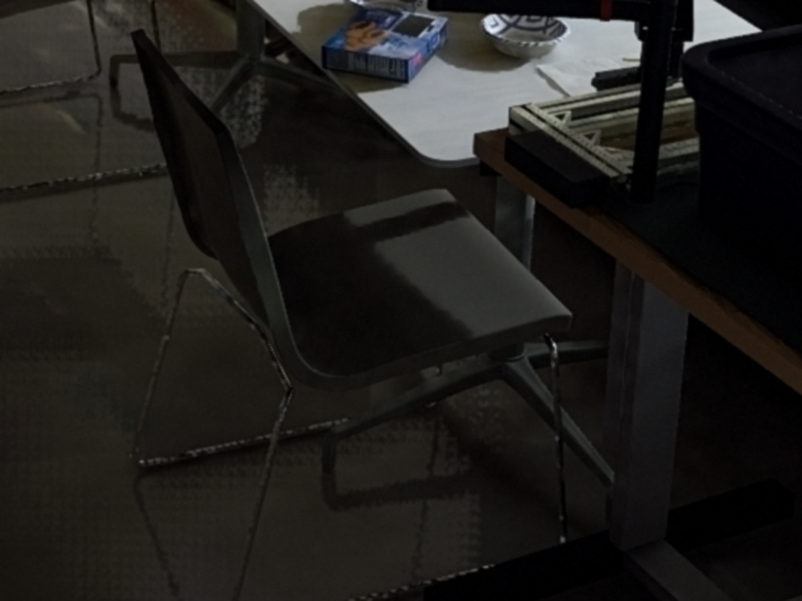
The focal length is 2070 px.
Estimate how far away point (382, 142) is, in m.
4.829
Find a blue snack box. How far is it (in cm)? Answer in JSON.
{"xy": [369, 49], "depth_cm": 323.3}
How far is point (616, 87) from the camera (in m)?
3.018
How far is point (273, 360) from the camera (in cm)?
318.2
